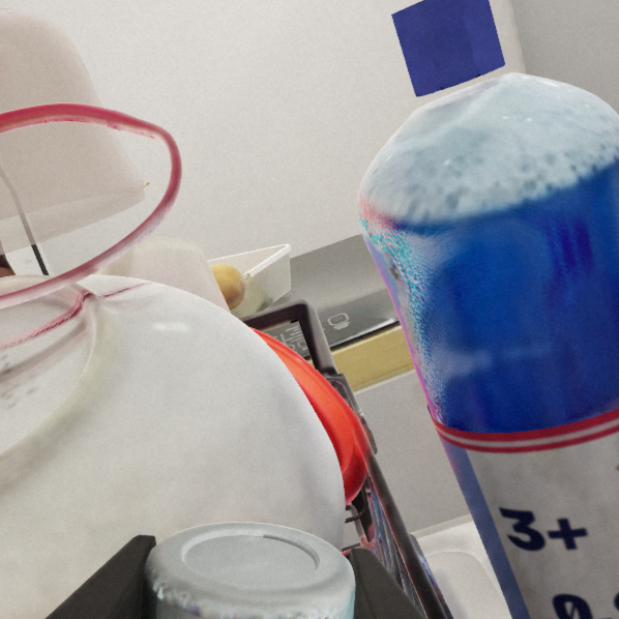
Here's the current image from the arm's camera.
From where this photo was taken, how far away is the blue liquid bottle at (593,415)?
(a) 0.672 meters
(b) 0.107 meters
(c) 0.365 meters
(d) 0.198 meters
(d) 0.198 meters
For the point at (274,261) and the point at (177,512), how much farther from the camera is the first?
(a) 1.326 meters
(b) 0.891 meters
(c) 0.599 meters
(b) 0.891 meters
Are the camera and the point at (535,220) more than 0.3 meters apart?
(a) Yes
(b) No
(b) No
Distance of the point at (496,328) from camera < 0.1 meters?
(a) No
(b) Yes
(a) No
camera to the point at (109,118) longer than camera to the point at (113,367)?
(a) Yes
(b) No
(a) Yes
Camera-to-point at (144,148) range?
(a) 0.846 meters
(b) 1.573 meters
(b) 1.573 meters
